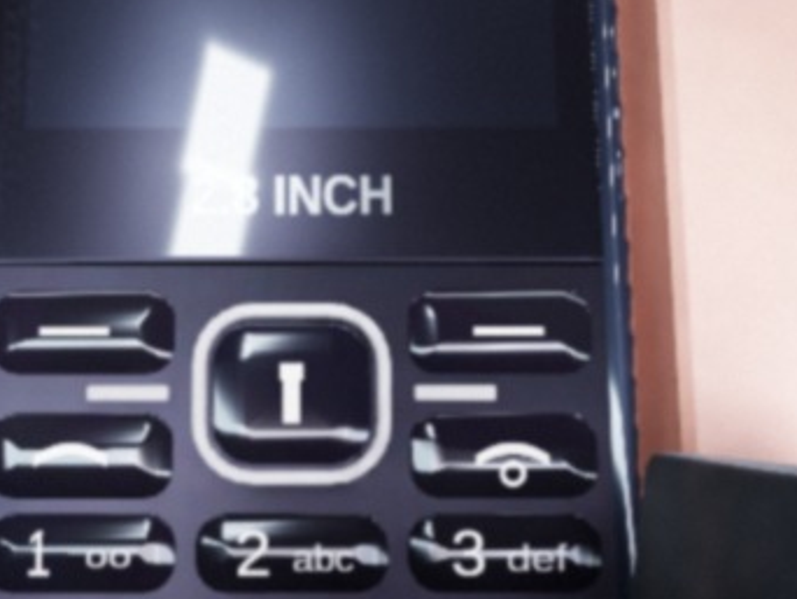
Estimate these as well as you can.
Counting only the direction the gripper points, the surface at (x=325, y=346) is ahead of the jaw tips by 0.8cm.
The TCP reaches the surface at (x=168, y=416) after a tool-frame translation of 0.7cm to the left, 0.7cm up and 0.6cm forward.
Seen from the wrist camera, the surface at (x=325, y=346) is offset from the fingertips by 0.5cm to the right.
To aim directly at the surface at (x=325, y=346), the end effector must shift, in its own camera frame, up.
